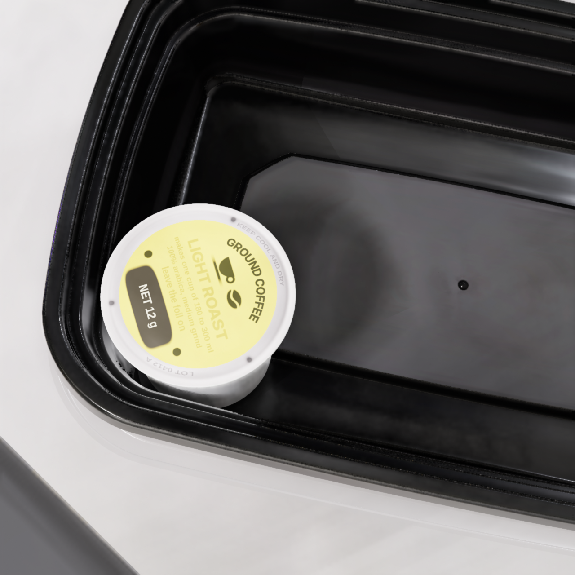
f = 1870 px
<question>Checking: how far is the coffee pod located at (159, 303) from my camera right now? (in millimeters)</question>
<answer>482 millimetres</answer>
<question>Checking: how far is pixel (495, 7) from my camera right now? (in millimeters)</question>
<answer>533 millimetres</answer>
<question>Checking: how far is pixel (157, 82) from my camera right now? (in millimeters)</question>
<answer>530 millimetres</answer>
